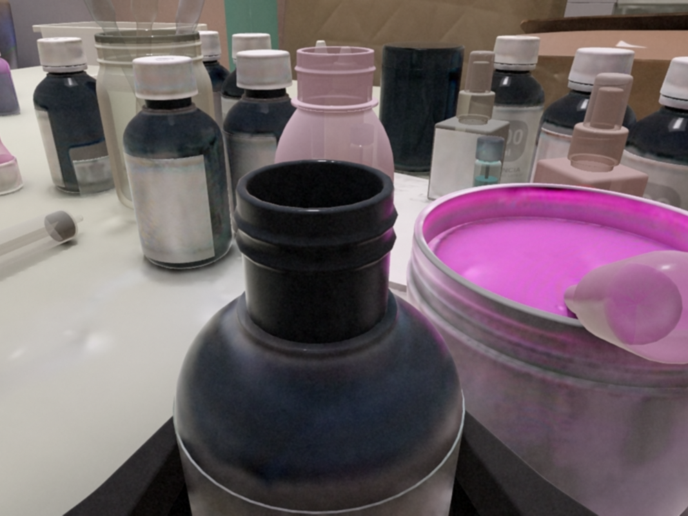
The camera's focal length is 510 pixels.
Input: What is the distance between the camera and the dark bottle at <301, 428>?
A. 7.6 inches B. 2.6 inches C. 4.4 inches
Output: B
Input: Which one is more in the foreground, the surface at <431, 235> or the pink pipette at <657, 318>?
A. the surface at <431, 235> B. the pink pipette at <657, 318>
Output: B
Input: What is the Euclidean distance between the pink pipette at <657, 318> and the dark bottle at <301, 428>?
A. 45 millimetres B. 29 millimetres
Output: A
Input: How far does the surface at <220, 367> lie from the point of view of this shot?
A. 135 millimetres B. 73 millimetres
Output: B
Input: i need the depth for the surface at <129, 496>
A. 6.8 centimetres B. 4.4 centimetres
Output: A
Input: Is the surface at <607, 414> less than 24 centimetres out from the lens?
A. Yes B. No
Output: A
